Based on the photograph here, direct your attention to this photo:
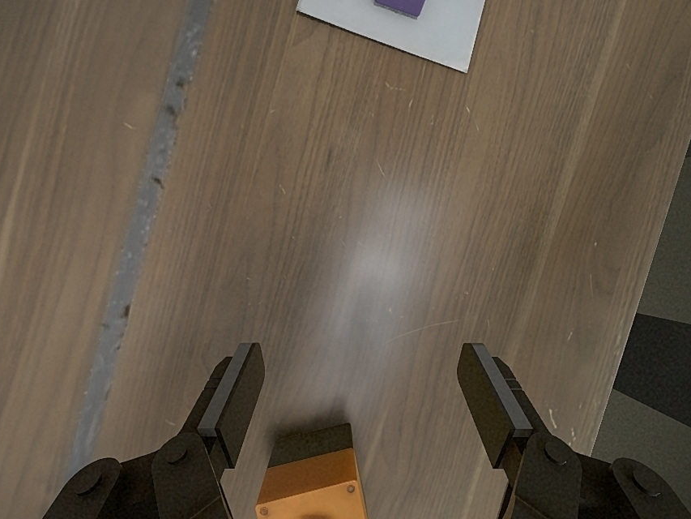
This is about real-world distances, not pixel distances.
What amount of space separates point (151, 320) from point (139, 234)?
7.4cm

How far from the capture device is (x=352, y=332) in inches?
9.82

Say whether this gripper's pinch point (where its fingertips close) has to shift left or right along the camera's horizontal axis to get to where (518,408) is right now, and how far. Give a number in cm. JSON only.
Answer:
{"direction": "right", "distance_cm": 4.7}

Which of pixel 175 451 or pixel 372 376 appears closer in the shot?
pixel 175 451

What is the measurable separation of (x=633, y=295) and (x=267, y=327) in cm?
35.4

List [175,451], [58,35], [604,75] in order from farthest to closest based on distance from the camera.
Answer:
[604,75] > [58,35] > [175,451]

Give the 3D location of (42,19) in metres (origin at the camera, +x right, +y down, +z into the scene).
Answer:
(-0.241, -0.190, 0.226)

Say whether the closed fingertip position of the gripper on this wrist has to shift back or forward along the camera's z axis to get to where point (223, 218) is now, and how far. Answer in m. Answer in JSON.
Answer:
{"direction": "forward", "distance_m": 0.116}

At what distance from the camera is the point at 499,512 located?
0.077 meters

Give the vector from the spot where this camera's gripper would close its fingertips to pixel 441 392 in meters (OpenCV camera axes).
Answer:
(0.083, 0.085, 0.133)

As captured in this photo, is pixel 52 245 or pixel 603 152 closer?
pixel 52 245

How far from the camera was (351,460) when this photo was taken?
0.678ft

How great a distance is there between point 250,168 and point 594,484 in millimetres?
262

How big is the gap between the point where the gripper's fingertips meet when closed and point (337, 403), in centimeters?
15.8

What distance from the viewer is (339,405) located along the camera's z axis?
0.825 feet

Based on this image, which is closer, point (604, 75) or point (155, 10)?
point (155, 10)

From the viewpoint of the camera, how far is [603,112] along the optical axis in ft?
0.832

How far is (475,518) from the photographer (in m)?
0.263

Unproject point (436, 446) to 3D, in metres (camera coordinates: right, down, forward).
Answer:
(0.086, 0.177, 0.258)

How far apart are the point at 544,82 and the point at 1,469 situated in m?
0.582

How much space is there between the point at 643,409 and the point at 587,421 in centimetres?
157.0

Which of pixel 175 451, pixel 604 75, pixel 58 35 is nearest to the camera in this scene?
pixel 175 451

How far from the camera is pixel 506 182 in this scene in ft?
0.825

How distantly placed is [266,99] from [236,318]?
0.191 metres

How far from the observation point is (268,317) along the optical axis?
0.245 meters

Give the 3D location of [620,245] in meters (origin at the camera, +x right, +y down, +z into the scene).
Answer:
(0.268, -0.014, 0.260)

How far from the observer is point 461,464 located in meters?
0.260
